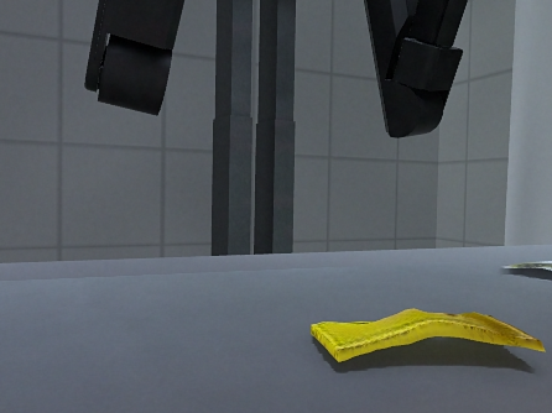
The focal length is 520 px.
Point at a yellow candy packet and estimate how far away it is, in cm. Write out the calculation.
Position in the image: (357, 334)
Edge pixels: (315, 338), (517, 328)
Size in pixels = √((517 - 315)² + (338 - 328)²) = 202 px
Actual size ≈ 5.7 cm
Depth = focal length · actual size / size in pixels = 520 · 5.7 / 202 = 14.7 cm
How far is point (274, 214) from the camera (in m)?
0.992
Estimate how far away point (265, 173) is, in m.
1.017
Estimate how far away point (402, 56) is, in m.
0.963
